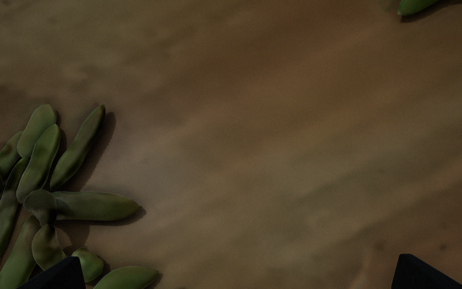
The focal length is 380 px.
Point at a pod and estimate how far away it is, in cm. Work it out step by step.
Pixel: (99, 204)
Edge pixels: (95, 191), (95, 219)
Size in the image = 219 - 191 = 28 px
Physical size ≈ 1.3 cm
Distance = focal length × physical size / size in the image = 380 × 1.3 / 28 = 17.6 cm
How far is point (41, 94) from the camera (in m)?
0.215
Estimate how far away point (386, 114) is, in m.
0.176
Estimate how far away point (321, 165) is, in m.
0.171
